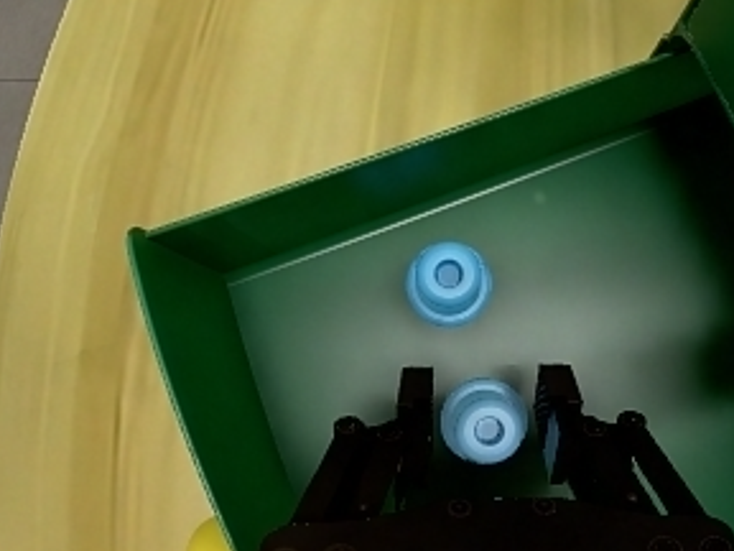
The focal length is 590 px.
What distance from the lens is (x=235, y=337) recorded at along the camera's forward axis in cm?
19.7

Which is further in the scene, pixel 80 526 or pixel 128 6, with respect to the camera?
pixel 128 6

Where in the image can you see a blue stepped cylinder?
(434, 279)

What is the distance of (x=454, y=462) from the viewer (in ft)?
0.619

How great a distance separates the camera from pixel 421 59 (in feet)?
0.974

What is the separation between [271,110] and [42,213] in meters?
0.154

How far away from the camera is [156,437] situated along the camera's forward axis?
0.947 ft

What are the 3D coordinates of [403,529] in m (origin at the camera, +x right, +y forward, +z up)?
(0.006, 0.106, -0.048)

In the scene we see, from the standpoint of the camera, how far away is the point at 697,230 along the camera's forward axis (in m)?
0.187

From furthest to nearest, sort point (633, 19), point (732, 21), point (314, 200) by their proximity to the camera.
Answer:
1. point (633, 19)
2. point (314, 200)
3. point (732, 21)

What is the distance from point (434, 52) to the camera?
0.297m

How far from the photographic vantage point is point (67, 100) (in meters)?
0.325

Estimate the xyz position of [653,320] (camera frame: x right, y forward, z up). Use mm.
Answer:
(97, 185, -18)

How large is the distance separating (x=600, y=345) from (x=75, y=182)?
29.0 cm

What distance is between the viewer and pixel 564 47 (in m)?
0.287

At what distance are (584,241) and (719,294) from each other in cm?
5.4

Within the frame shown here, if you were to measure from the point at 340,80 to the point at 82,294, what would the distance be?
185 millimetres
